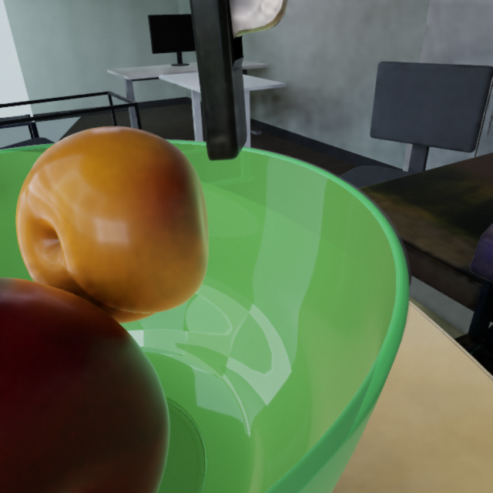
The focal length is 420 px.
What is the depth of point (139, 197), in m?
0.10
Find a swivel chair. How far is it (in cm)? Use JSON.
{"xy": [420, 98], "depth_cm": 155.6}
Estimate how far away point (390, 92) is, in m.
1.62
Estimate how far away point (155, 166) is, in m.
0.11
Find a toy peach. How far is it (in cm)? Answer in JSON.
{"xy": [135, 236], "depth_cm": 10.3}
